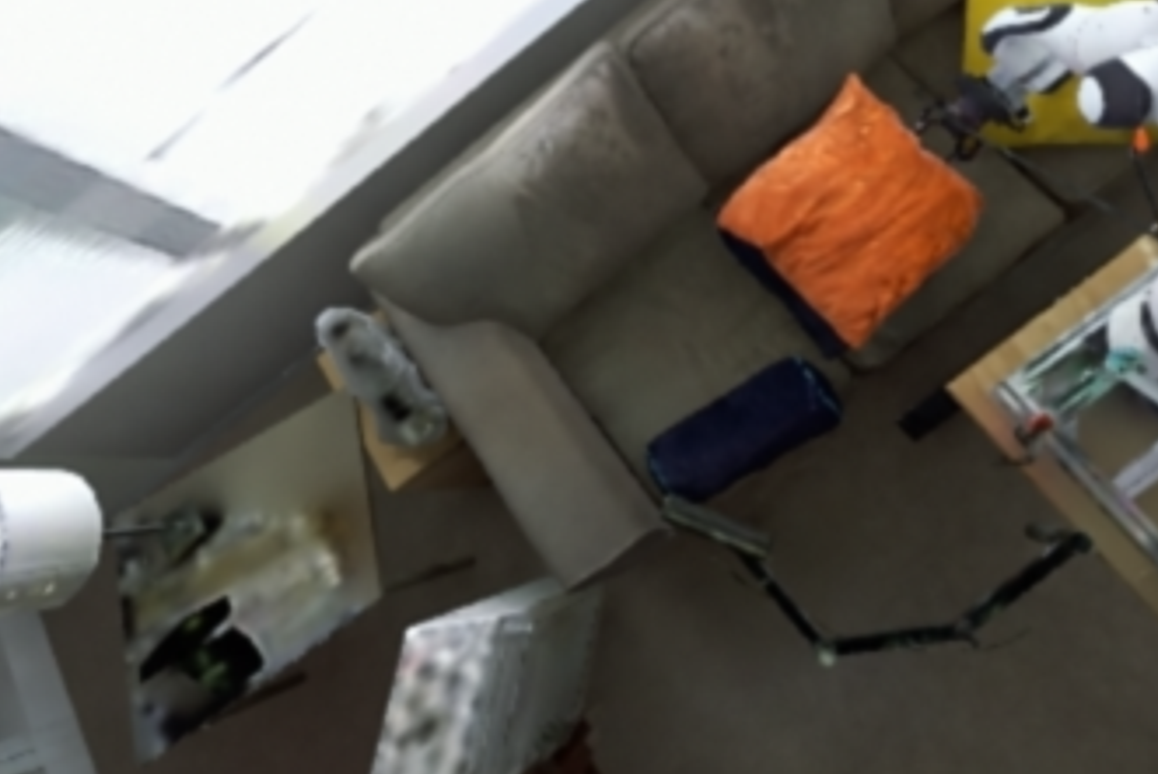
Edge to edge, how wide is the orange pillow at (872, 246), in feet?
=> My estimate is 1.2 feet.
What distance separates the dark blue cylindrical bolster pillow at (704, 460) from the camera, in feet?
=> Looks like 5.4 feet.
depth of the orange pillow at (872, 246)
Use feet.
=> Estimated at 4.9 feet.
